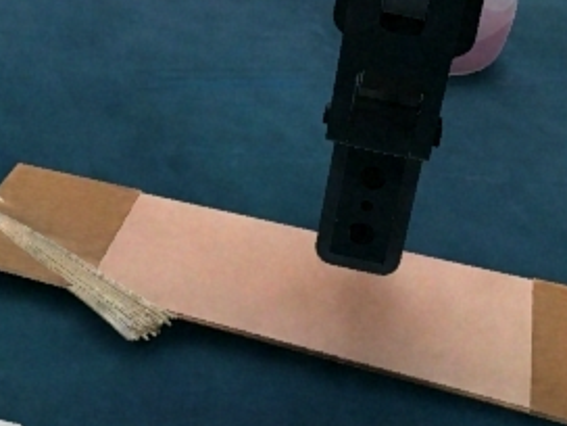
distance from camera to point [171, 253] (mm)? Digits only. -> 438
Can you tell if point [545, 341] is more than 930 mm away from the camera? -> No.
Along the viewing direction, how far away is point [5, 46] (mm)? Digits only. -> 545
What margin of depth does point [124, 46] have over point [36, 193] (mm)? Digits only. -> 107
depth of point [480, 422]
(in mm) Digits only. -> 402
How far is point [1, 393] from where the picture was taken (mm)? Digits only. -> 379
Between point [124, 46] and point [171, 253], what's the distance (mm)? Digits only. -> 147
